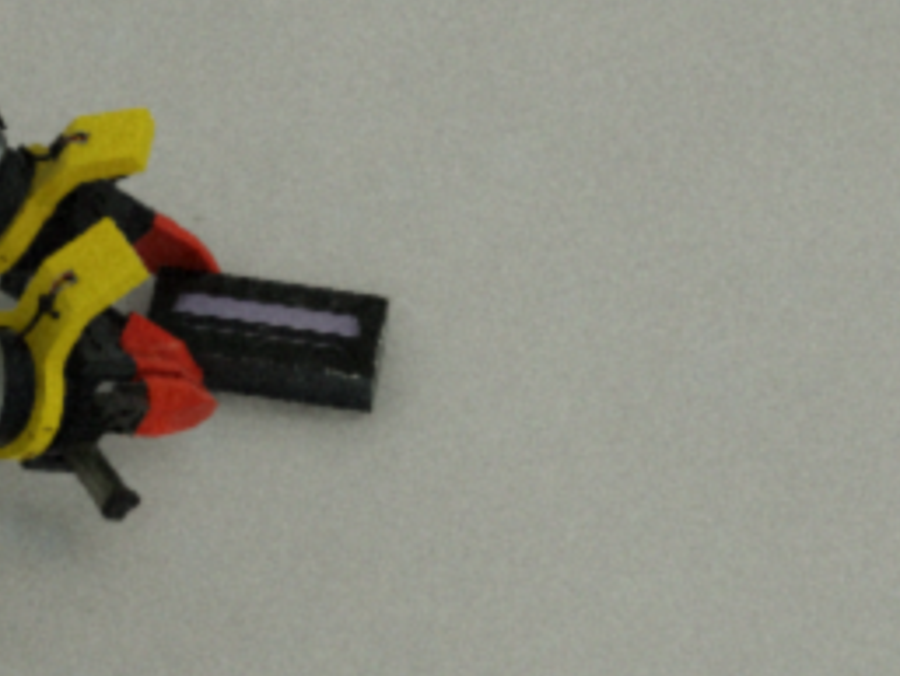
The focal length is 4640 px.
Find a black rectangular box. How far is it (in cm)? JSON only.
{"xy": [239, 320], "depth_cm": 220.0}
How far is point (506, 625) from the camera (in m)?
2.111
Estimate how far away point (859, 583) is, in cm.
213.4
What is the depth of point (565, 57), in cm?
236.4
